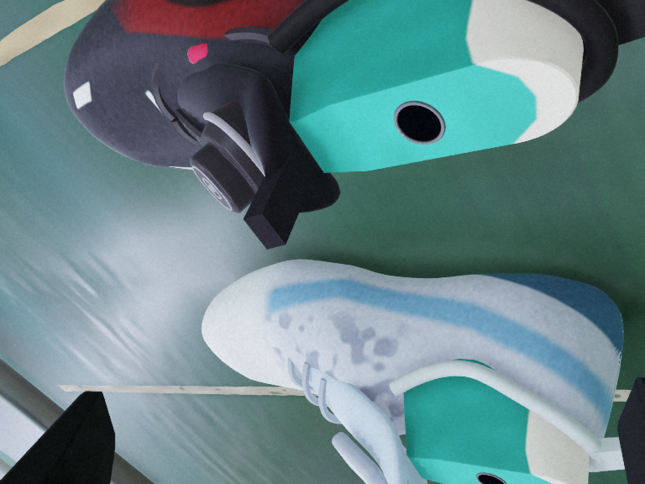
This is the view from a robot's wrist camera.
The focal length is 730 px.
Operator: Should the hand be moved left or right to match up with pixel (483,131)? Format: JSON
Robot: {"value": "right"}
Operator: how far pixel (124,150) from gripper fingers
Give it in inches. A rough figure will do. Format: JSON
Robot: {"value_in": 9}
Operator: How far left or right of the fingertips is pixel (291,298)? Give it in inches. A rough figure will do. Format: JSON Count right as positive.
Robot: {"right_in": -1}
